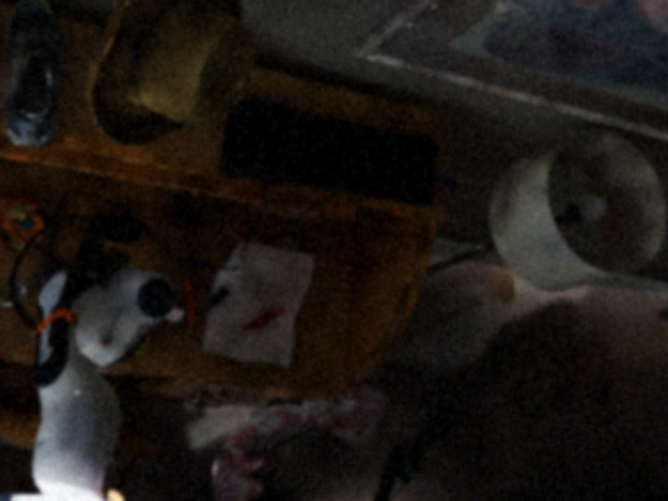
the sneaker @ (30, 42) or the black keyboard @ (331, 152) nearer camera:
The sneaker
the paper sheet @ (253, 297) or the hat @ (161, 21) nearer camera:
The hat
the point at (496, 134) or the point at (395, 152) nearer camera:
The point at (395, 152)
